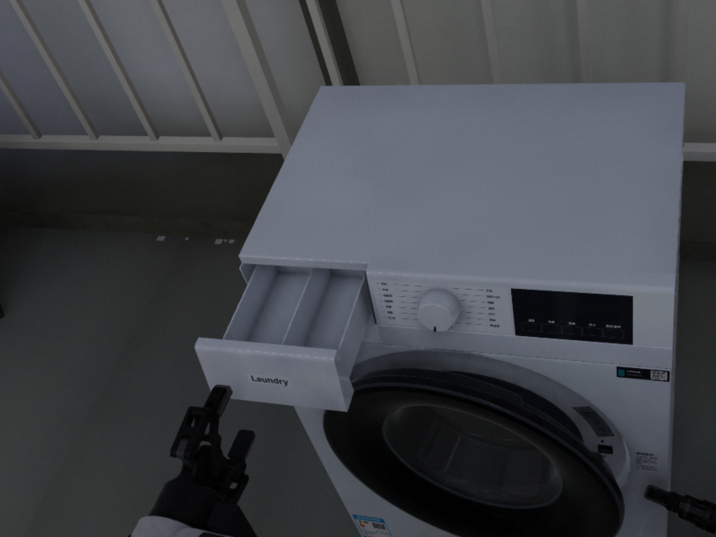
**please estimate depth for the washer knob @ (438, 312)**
113 centimeters.

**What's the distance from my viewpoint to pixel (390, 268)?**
117 centimeters.

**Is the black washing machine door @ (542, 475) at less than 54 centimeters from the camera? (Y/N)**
N.

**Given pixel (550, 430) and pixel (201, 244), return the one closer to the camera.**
Pixel (550, 430).

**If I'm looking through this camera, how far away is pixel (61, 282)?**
261 centimeters.

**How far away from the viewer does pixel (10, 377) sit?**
240 centimeters.

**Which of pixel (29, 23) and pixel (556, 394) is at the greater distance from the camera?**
Pixel (29, 23).

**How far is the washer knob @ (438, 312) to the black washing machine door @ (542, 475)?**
37 centimeters.

